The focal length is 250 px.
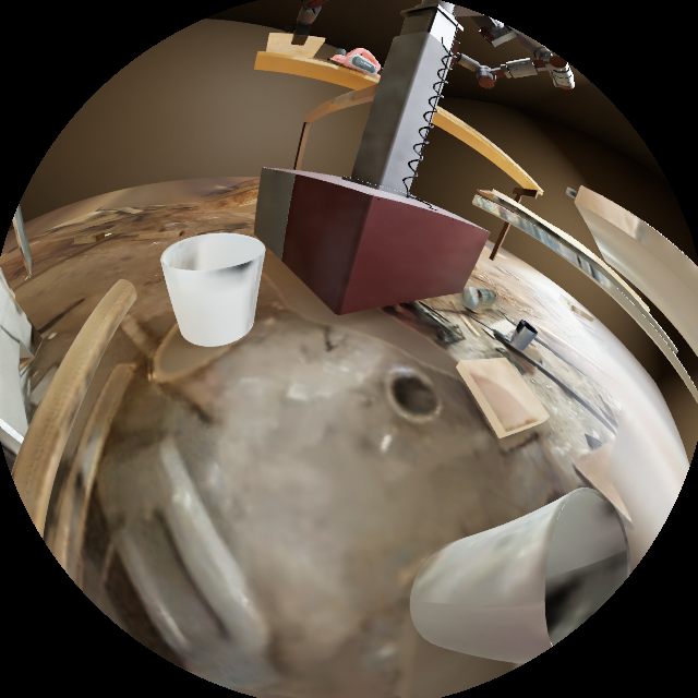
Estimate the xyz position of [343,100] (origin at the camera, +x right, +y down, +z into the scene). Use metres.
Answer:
(-0.034, -1.398, 0.902)

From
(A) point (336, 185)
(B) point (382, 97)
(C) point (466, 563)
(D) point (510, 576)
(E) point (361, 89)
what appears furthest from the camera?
(E) point (361, 89)

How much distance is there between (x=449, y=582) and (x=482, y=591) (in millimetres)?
56

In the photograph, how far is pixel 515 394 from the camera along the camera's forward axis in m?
0.511

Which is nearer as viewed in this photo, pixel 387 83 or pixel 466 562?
pixel 466 562

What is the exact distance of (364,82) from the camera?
645 millimetres

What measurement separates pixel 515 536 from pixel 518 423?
1.217ft

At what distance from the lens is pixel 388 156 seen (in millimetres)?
532

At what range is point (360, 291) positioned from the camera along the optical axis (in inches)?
20.04

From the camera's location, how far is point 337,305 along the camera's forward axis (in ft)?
1.660

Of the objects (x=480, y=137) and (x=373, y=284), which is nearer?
(x=373, y=284)

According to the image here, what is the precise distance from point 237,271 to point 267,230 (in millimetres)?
439

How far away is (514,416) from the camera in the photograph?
0.452 m

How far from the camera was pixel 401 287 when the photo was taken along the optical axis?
1.931 feet

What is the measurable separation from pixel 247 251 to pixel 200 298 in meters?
0.178

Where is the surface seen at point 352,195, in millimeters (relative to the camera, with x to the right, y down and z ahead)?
(7, -272, 384)

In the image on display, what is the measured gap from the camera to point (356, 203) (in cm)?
38.4
